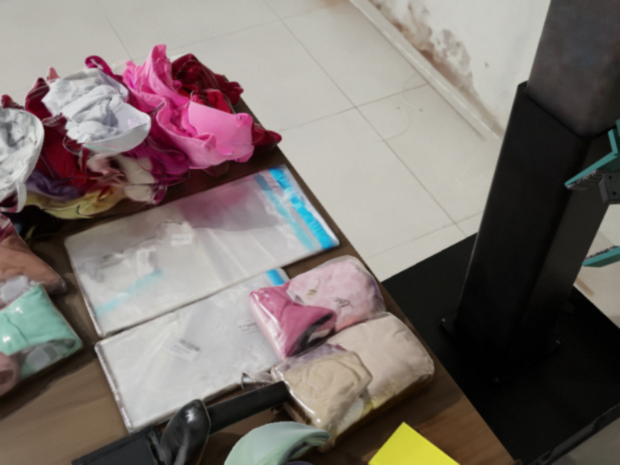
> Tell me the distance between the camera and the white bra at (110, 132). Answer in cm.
115.4
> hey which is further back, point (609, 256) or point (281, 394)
point (281, 394)
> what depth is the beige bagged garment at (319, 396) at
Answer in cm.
97.2
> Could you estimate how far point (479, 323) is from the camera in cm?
141.3
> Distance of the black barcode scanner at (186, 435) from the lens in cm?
91.8
